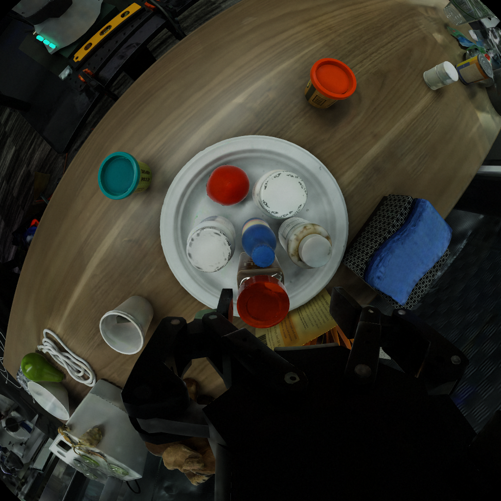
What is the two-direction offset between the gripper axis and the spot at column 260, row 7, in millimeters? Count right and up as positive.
-5, 351
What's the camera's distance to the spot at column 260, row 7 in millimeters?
199
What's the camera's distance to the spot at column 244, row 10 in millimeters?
200
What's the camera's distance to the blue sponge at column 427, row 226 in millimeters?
197
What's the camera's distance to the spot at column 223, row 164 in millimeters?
248
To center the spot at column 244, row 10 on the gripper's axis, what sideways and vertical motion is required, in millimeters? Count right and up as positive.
-27, 344
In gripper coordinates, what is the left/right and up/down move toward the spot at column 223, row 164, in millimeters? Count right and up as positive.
-49, 105
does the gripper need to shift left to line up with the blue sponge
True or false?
false
